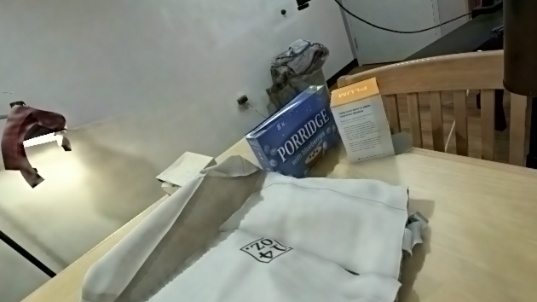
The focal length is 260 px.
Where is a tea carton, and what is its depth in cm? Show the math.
Pixel: (365, 145)
Opposite edges: (355, 82), (382, 157)
Apparent size = sqrt((382 - 355)^2 + (157 - 82)^2) = 80 px
True size: about 14.9 cm
Distance = focal length * true size / apparent size = 260 * 14.9 / 80 = 48.4 cm
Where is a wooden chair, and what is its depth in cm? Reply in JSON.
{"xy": [450, 68], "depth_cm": 49.5}
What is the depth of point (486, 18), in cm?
79.4
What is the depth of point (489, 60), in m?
0.447
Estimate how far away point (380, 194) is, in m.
0.359
